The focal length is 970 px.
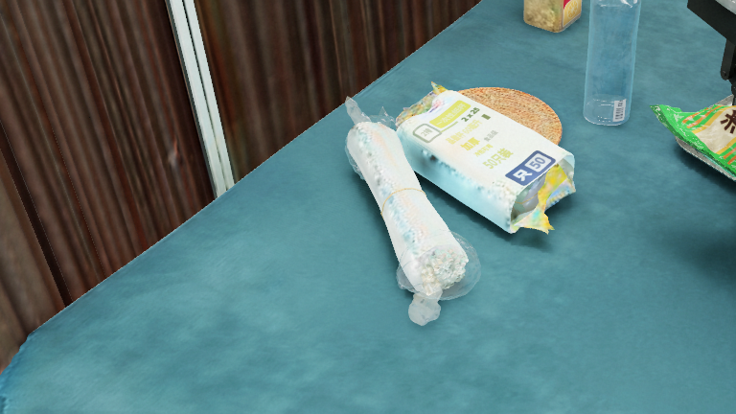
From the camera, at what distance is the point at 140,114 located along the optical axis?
3.440 feet

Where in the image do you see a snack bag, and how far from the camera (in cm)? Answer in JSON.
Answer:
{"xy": [720, 144], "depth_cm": 80.6}

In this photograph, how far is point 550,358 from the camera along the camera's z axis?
0.809m

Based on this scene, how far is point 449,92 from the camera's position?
1021mm

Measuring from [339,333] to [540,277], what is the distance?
0.189 meters

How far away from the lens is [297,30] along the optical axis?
3.981ft

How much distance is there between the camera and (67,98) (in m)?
0.915

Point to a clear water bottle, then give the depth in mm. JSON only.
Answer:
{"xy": [607, 86], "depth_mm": 1014}

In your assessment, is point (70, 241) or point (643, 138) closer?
point (70, 241)

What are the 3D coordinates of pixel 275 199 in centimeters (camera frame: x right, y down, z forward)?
(-9.5, -0.7, 100.1)

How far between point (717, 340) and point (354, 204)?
369 mm

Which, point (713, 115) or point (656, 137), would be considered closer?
point (713, 115)

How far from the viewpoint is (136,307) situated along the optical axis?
0.899 m

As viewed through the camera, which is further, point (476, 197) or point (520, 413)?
point (476, 197)

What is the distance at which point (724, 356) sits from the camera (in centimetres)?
79.5

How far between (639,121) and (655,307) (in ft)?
0.908

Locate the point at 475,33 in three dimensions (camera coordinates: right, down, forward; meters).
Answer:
(0.135, -0.218, 1.219)

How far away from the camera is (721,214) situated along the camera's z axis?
0.925 metres

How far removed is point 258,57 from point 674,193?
525mm
